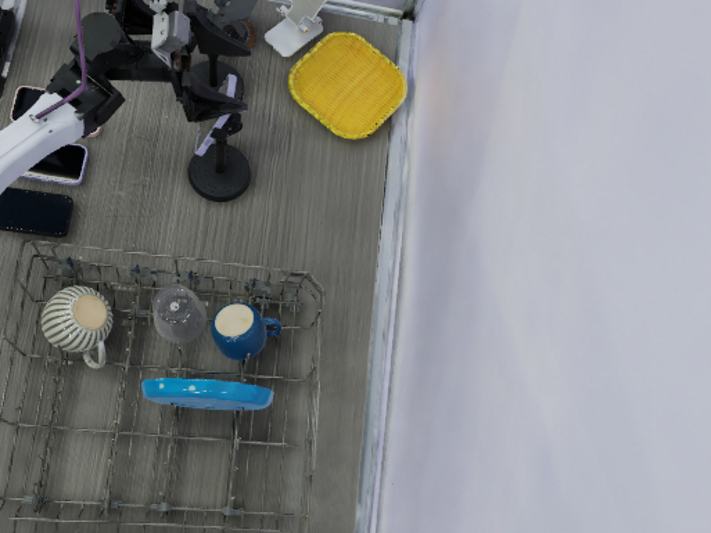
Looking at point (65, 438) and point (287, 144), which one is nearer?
point (65, 438)

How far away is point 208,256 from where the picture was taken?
1352mm

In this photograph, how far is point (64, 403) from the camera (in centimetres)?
123.4

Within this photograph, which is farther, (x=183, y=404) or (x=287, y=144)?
(x=287, y=144)

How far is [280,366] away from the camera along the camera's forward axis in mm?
1315

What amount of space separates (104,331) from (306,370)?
0.343 m

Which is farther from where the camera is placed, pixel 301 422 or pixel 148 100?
pixel 148 100

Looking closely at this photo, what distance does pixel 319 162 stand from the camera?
56.96 inches

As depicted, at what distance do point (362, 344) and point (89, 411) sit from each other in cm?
46.8

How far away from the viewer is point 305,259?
1.383m

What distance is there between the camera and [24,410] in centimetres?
122.0

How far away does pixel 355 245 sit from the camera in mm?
1408

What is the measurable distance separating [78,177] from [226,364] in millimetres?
418

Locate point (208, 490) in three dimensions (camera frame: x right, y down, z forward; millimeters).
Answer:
(-238, 363, 1232)

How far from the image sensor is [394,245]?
1442 mm

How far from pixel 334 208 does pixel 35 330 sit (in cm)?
55.4

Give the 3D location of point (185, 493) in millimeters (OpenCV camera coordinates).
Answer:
(-274, 365, 1224)

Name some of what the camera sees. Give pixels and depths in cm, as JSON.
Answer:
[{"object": "white striped mug", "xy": [78, 330], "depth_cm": 114.4}, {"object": "wicker tray", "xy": [354, 85], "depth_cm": 150.9}, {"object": "blue mug", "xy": [236, 326], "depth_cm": 120.0}]
